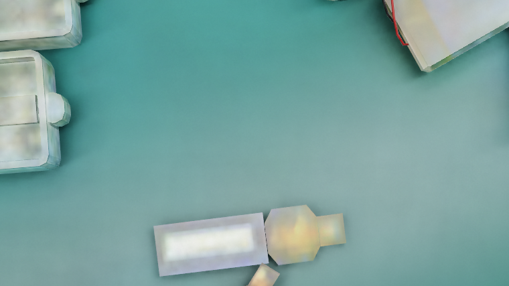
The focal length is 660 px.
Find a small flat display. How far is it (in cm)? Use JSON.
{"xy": [282, 235], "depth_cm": 15.4}
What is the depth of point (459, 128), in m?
0.155
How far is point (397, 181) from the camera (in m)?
0.155
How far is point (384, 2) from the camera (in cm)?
14.7
